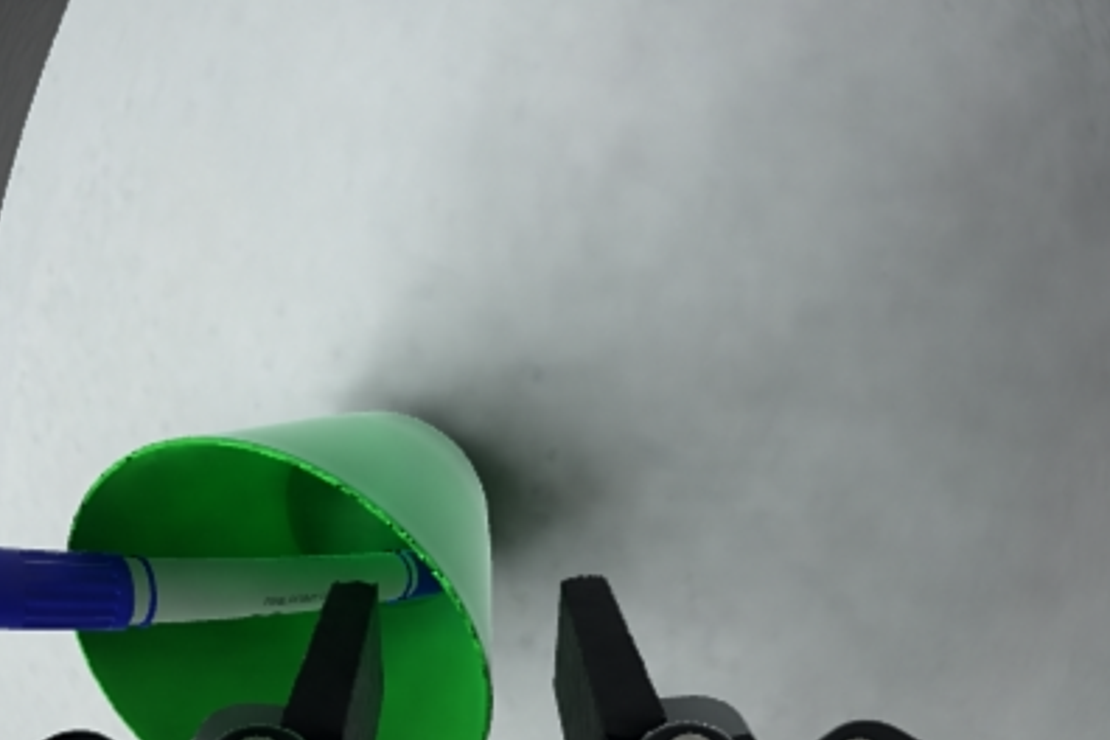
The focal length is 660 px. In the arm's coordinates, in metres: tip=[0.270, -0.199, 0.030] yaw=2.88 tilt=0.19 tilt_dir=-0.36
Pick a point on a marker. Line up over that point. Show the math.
Marker: at (306, 581)
Where the gripper would land: (484, 596)
Error right in the image ≈ -0.035 m
Error up in the image ≈ 0.000 m
Image right, in the arm's axes = (cos(yaw), sin(yaw)) = (cos(2.88), sin(2.88)) = (-0.966, 0.259)
Image up, in the arm's axes = (-sin(yaw), cos(yaw)) = (-0.259, -0.966)
Move = error right · image right + error up · image up = -0.035 · (-0.966, 0.259) + 0.000 · (-0.259, -0.966) = (0.034, -0.009) m
Goal = tip + move = (0.270, -0.199) + (0.034, -0.009) = (0.304, -0.208) m
Distance to move = √(0.034² + (-0.009)²) = 0.035 m
Lined up already (within 0.02 m)? 0.035 ≥ 0.02, so no
